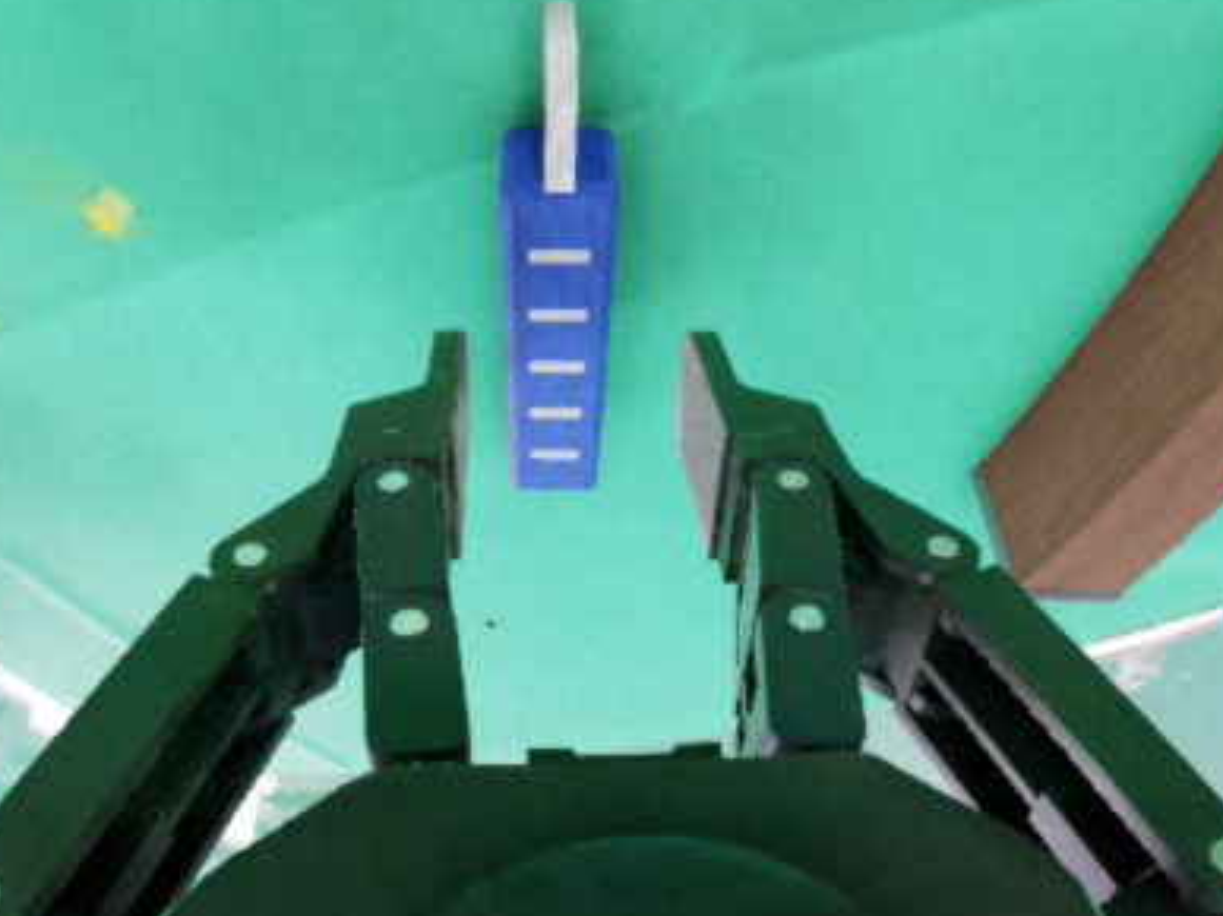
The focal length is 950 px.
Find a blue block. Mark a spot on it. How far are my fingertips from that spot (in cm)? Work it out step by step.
Where the fingertips would meet: pixel (575, 377), depth ≈ 16.8 cm
Blue block: pixel (545, 238), depth ≈ 16.8 cm
Forward = object depth − fingertip depth = 16.8 − 16.8 = 0.0 cm
Right of the fingertips ≈ -0.5 cm
Down from the fingertips ≈ -2.5 cm
Total distance = √(forward² + right² + down²) = √(0.0² + (-0.5)² + (-2.5)²) = 2.5 cm
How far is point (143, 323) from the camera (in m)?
0.22
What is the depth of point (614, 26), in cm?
15.9
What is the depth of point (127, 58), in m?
0.16
